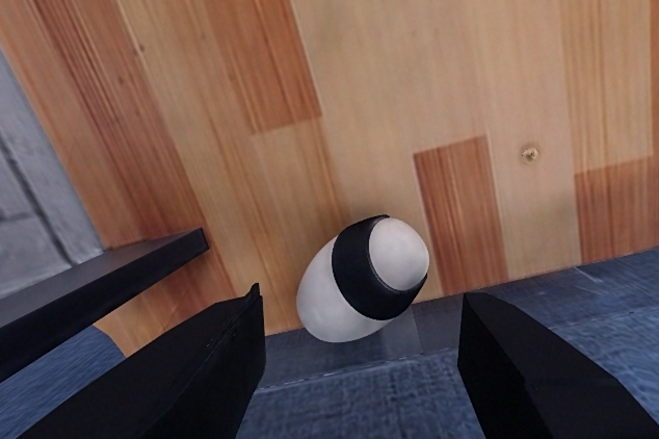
the spot at pixel (90, 187) alignment move from the tool axis (cm) = left: 11.6 / up: 2.9
vertical error from the gripper axis to the spot at pixel (521, 98), wrist view (cm) = up: 6.5
Euclidean distance to the spot at pixel (544, 263) from fingertips (cm) = 9.0
the spot at pixel (521, 98) depth along approach from the fingertips (cm) = 4.3
sideways move to the spot at pixel (521, 98) (cm) = right: 5.9
end effector approach offset of the spot at pixel (90, 187) (cm) = 4.7
